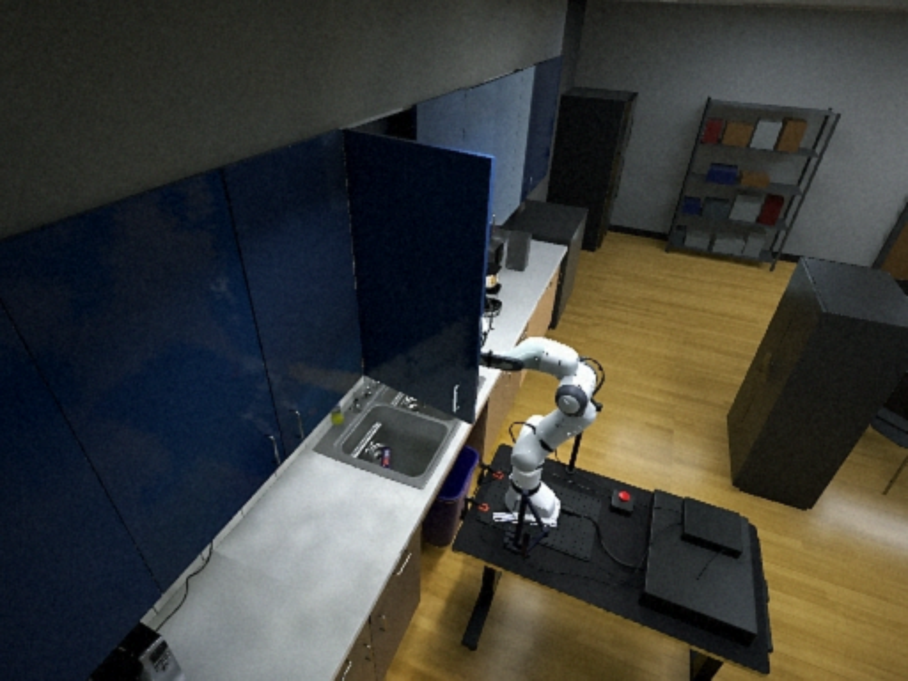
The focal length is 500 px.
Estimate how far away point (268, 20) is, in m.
1.033
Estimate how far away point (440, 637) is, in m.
2.419
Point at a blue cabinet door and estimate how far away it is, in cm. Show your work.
Location: (176, 383)
Opposite edges: (65, 421), (262, 356)
Size in the image = sqrt((262 - 65)^2 + (421 - 356)^2) = 207 px
Actual size ≈ 44.3 cm
Depth = focal length * actual size / size in the image = 500 * 44.3 / 207 = 107.0 cm
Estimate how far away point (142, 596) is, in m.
1.063
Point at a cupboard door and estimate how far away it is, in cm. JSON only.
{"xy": [508, 116], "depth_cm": 265.4}
